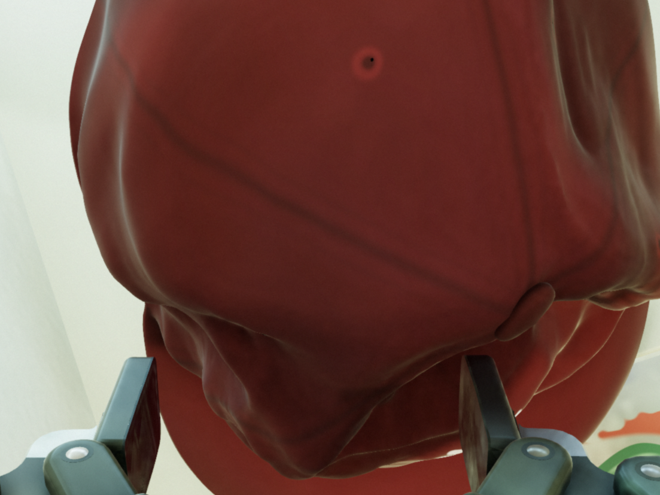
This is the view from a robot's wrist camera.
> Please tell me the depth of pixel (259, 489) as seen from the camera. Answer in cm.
33.0
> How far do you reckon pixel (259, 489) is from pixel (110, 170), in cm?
16.0
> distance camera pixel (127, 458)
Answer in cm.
17.5
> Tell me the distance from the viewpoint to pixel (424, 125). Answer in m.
0.167
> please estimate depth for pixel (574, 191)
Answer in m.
0.175
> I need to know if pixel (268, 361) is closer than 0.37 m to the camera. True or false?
True.
